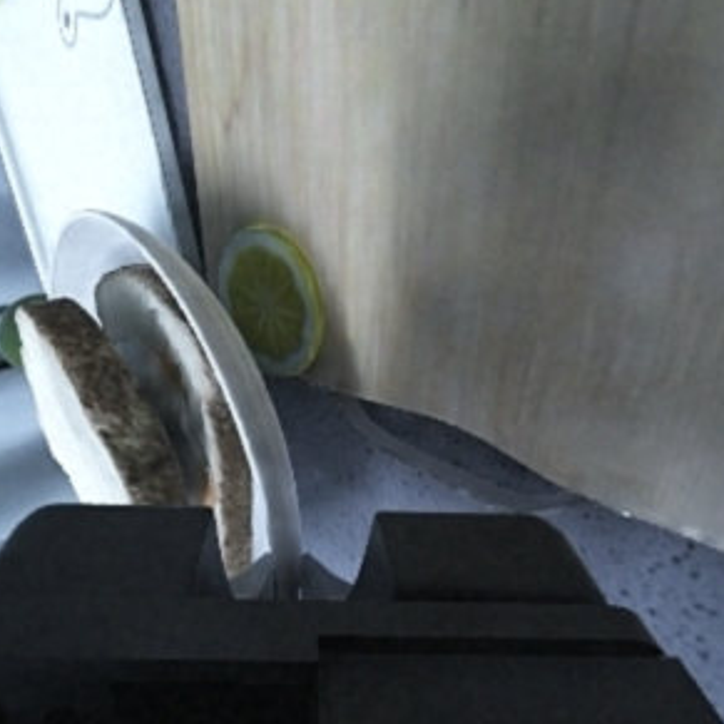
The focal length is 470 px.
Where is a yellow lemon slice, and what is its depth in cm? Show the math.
Position in the image: (279, 282)
Edge pixels: (237, 234), (310, 362)
Apparent size = sqrt((310 - 237)^2 + (362 - 234)^2) = 147 px
Real size ≈ 5.6 cm
Depth = focal length * real size / apparent size = 470 * 5.6 / 147 = 17.9 cm
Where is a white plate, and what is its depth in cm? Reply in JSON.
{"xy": [98, 247], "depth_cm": 19.8}
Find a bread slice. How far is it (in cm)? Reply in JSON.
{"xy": [83, 406], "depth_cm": 13.8}
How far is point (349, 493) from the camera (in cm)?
21.2
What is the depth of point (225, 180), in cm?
18.0
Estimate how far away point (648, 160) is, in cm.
8.6
